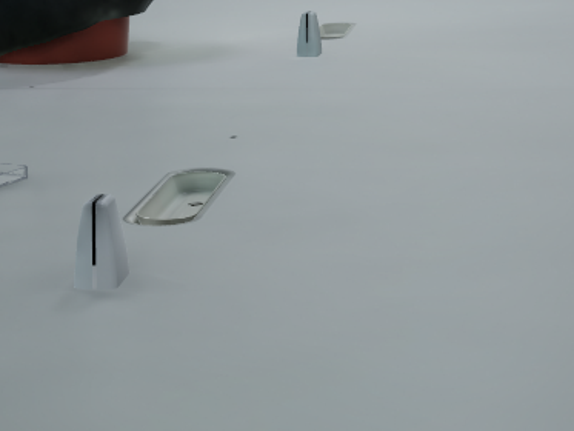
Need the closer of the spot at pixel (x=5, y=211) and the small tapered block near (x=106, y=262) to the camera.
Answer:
small tapered block near (x=106, y=262)
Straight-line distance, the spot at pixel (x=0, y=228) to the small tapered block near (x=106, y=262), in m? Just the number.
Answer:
0.21
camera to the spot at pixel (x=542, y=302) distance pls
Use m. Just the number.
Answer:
1.08
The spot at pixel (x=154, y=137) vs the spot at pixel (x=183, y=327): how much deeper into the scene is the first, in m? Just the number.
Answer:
0.66
